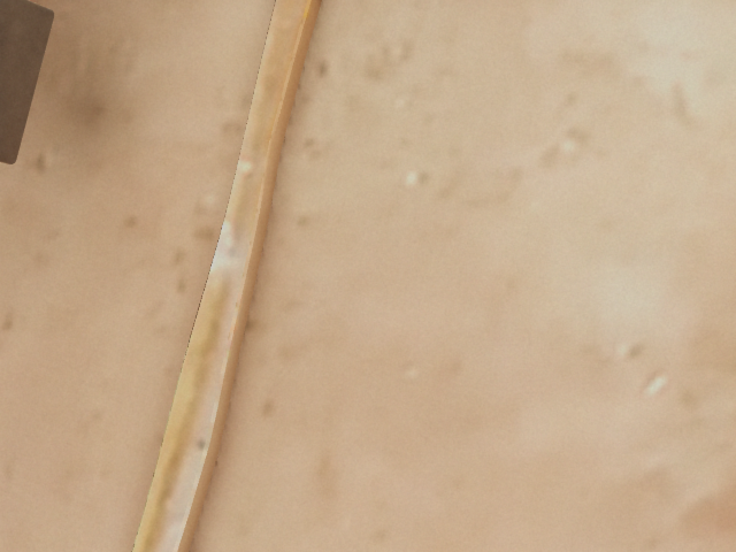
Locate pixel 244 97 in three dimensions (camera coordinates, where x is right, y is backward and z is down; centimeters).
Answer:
(-2.6, -52.1, -3.8)

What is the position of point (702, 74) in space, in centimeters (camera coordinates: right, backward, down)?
(6.5, -48.0, -3.9)

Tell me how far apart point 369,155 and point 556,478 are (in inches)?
3.23

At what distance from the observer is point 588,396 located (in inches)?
18.42

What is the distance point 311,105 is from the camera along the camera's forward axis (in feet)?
1.684

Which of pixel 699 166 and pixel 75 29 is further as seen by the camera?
pixel 75 29

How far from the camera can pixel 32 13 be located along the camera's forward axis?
0.452 metres

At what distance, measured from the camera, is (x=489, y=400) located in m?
0.476

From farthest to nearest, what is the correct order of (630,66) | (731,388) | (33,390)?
(33,390) → (630,66) → (731,388)

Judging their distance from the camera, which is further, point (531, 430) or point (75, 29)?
point (75, 29)

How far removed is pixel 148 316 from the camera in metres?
0.513

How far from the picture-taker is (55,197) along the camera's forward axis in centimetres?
53.2

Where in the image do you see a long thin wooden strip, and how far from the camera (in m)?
[225,320], 0.498 m

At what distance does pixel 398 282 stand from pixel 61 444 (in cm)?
8.0

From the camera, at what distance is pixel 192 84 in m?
0.527

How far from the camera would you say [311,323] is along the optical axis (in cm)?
49.7

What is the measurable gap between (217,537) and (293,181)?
76mm
